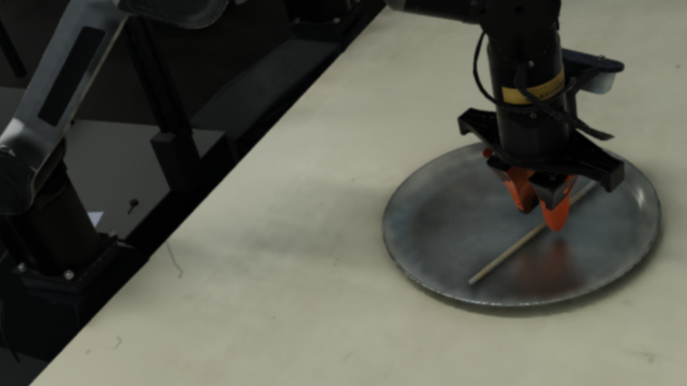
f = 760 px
Distance from camera to pixel (559, 201): does it exceed 40 inches?
Answer: no
Could you figure out which of pixel (358, 367) and pixel (81, 295) is farther away? Reply in plain English.
Answer: Pixel (81, 295).
How far does the camera sit from pixel (261, 287)? Reply in plain English.
Answer: The camera is 29.9 inches from pixel (261, 287).
Tell me: pixel (220, 219) or pixel (540, 150), which is nearer the camera? Reply in plain English.
Answer: I'd say pixel (540, 150).
